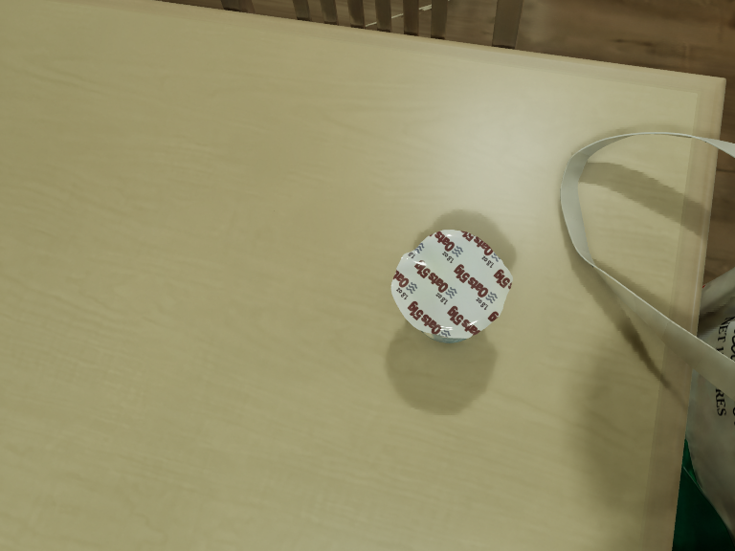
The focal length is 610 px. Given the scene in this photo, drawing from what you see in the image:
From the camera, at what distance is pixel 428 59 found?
693mm

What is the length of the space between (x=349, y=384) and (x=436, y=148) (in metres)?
0.268

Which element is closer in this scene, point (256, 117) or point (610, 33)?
point (256, 117)

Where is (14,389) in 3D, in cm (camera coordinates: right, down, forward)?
(-36.8, 11.9, 63.3)

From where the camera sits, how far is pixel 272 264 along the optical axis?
64.0cm

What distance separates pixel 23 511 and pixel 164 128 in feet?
1.413

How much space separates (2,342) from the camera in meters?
0.652

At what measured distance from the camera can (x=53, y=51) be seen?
76.7cm

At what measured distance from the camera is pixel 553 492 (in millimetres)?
539

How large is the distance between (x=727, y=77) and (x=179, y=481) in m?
1.545

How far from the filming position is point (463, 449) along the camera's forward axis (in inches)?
22.02

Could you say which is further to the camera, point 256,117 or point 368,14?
point 368,14

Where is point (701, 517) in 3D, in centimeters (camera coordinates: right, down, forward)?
(34.1, 24.7, 62.0)

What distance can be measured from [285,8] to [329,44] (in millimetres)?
1124

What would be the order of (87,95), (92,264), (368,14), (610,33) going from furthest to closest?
(368,14) → (610,33) → (87,95) → (92,264)

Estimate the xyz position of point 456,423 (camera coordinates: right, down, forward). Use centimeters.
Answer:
(8.3, 13.8, 56.7)

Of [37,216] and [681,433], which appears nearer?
[681,433]

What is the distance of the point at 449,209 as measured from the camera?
0.634 meters

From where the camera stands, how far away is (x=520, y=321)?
0.589 meters

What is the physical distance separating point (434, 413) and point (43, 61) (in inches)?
25.46

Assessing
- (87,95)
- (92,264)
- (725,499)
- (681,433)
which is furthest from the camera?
(87,95)

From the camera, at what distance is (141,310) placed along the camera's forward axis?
2.109 ft

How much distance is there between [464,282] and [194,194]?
0.331m
